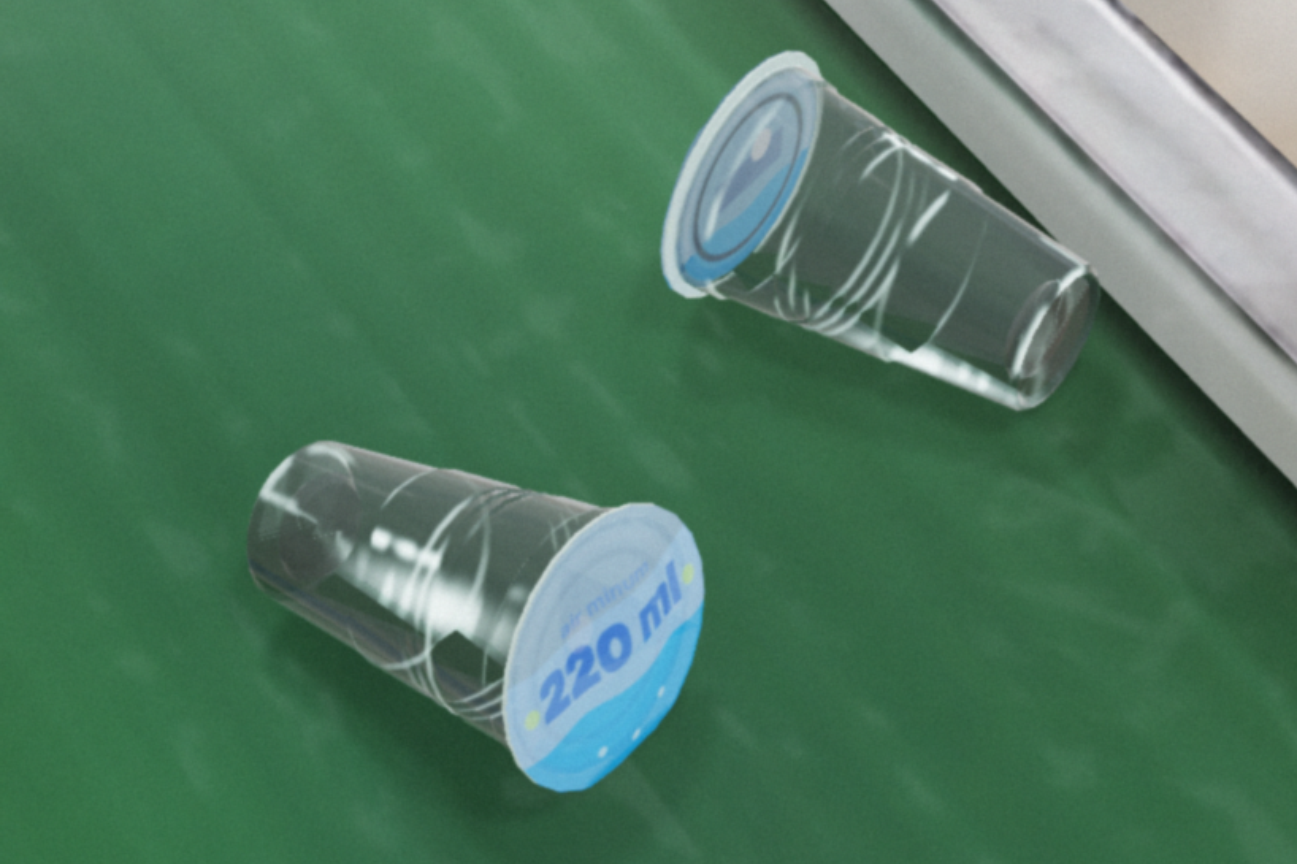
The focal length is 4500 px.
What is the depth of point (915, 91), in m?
1.104
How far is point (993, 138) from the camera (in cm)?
107.3
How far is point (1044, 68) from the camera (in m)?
1.054
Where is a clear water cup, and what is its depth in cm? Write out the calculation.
Position in the image: (454, 582)
Edges: (311, 443), (676, 698)
Size in the image = sqrt((676 - 311)**2 + (698 - 443)**2) = 445 px
Real size ~ 9.8 cm
Depth = focal length * real size / size in the image = 4500 * 9.8 / 445 = 99.1 cm
